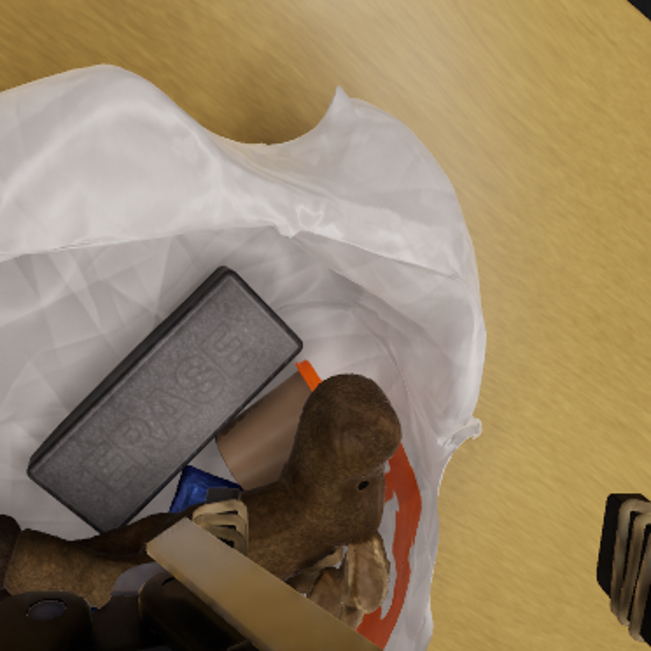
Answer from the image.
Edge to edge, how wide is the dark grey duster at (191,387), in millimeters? 53 millimeters.
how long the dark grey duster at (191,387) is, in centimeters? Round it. 12 centimeters.
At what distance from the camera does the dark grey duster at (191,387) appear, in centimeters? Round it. 32 centimeters.
